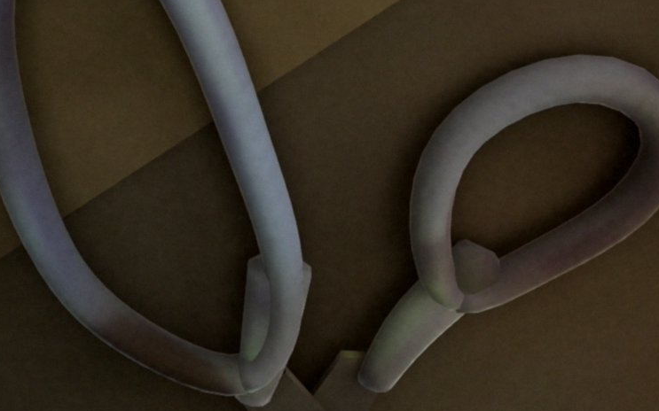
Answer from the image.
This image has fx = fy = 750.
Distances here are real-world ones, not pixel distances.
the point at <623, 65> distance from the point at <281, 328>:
6.4 centimetres
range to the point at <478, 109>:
10.1 centimetres
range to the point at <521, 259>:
12.0 centimetres
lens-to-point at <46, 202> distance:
10.7 centimetres
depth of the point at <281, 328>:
12.2 centimetres
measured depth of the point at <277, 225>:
10.9 centimetres
